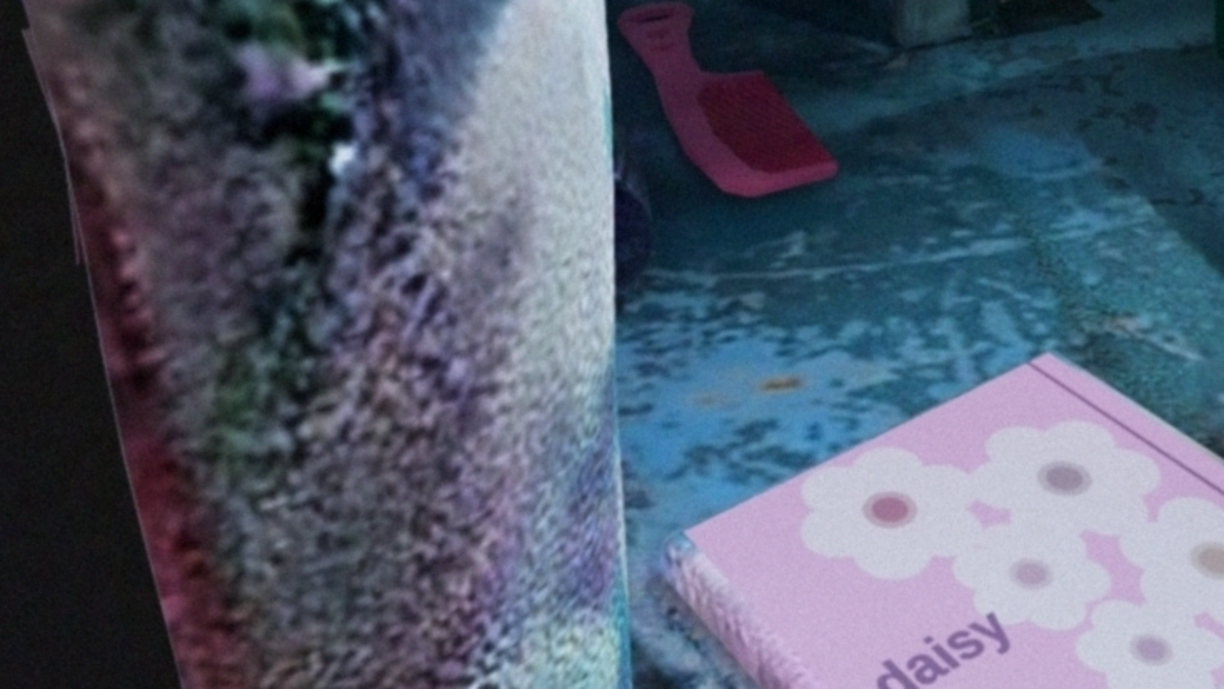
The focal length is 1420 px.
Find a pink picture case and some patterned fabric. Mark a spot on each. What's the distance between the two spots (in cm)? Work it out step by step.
Pink picture case: pixel (1151, 643), depth ≈ 24.3 cm
Patterned fabric: pixel (431, 586), depth ≈ 15.0 cm
Difference across the image ≈ 10.0 cm
Depth difference = 24.3 − 15.0 = 9.3 cm
Straight-line distance = √(difference across the image² + depth difference²) = √(10.0² + 9.3²) = 13.7 cm
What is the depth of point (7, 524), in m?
0.191
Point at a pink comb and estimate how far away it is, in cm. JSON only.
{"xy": [741, 154], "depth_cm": 42.3}
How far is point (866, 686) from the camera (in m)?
0.240
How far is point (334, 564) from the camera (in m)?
0.144
